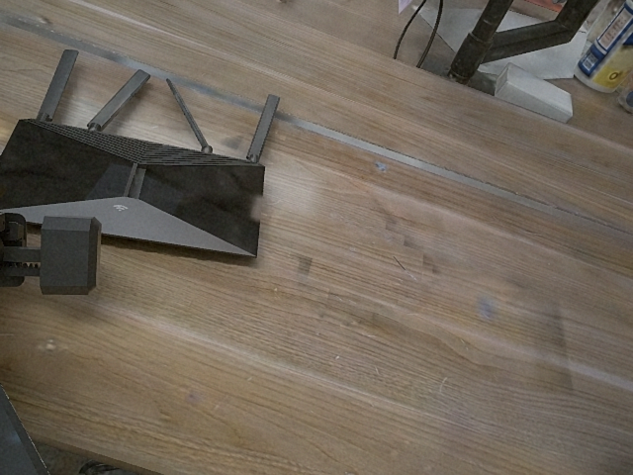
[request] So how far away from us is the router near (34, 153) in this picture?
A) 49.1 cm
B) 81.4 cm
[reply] A
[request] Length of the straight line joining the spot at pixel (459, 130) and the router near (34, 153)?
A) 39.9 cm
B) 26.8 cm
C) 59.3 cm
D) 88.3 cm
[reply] C
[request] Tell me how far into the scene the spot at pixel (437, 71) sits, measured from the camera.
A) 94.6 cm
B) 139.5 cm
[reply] A
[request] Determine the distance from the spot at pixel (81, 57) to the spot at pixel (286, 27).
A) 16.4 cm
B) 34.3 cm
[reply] B
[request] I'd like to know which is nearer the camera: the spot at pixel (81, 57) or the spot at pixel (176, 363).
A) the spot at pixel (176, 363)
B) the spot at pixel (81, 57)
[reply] A
